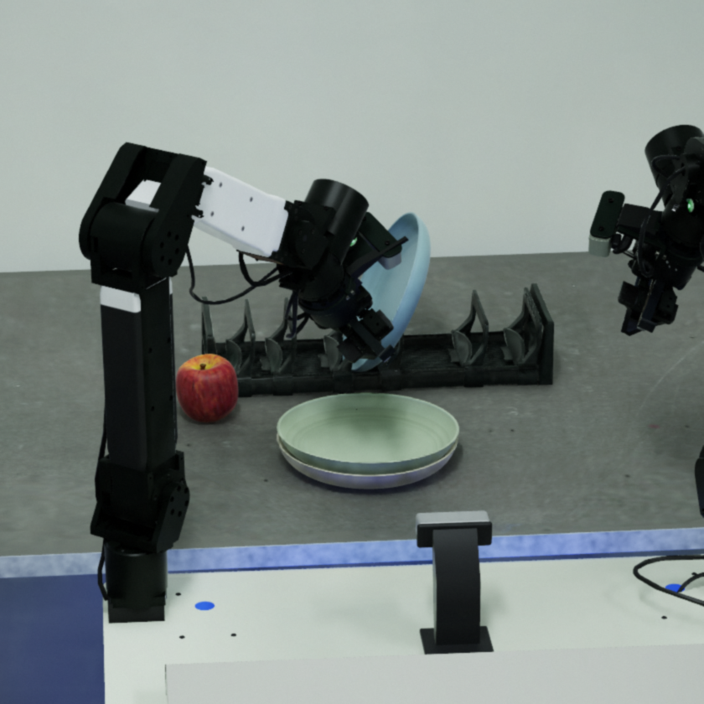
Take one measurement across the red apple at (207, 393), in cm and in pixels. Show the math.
Real size: about 7.7 cm
Opposite edges: (207, 354), (207, 422)
Size in pixels = 422 - 354 = 68 px
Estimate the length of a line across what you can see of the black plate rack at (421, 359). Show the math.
Real size: about 40.3 cm
Opposite edges: (202, 347), (553, 333)
Size in pixels = sqrt((553 - 202)^2 + (347 - 333)^2) = 351 px
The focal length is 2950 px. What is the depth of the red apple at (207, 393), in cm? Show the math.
Depth = focal length * real size / size in pixels = 2950 * 7.7 / 68 = 334.0 cm
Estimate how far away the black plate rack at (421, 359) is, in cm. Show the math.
Depth = focal length * real size / size in pixels = 2950 * 40.3 / 351 = 338.7 cm
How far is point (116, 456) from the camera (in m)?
2.828
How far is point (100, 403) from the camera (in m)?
3.348
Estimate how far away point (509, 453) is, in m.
3.223
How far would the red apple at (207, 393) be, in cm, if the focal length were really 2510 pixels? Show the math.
Depth = focal length * real size / size in pixels = 2510 * 7.7 / 68 = 284.2 cm
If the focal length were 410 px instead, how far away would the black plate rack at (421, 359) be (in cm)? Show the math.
Depth = focal length * real size / size in pixels = 410 * 40.3 / 351 = 47.1 cm
